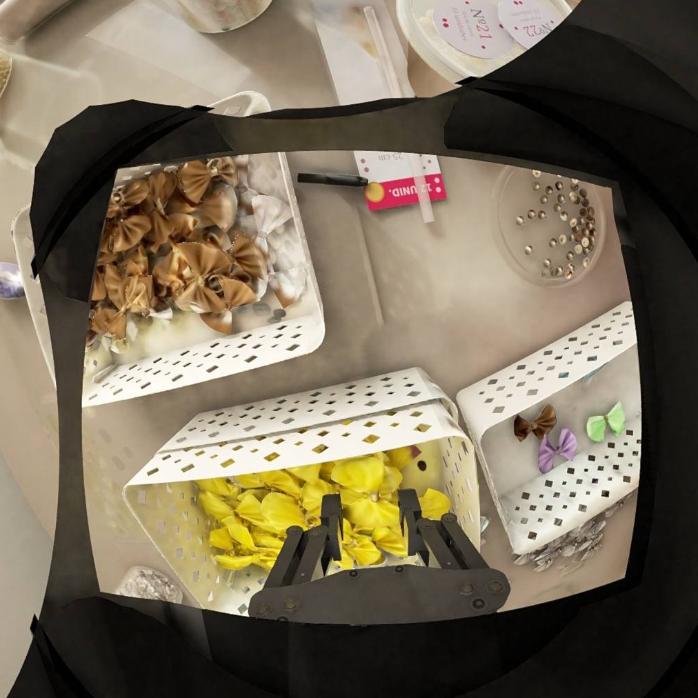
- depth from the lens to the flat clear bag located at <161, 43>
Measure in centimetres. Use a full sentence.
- Measured from the camera, the flat clear bag located at <161, 43> is 16.6 centimetres away.
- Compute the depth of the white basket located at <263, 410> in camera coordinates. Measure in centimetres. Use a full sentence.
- The scene depth at the white basket located at <263, 410> is 21.9 centimetres.
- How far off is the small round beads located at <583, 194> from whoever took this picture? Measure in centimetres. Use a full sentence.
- The camera is separated from the small round beads located at <583, 194> by 20.0 centimetres.
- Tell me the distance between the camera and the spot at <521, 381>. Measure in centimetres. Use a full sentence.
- The distance from the camera to the spot at <521, 381> is 20.9 centimetres.
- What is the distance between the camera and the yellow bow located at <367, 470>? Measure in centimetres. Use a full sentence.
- The photo places the yellow bow located at <367, 470> at a depth of 15.7 centimetres.
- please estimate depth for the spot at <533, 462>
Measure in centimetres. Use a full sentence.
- The distance from the camera to the spot at <533, 462> comes out to 26.4 centimetres.
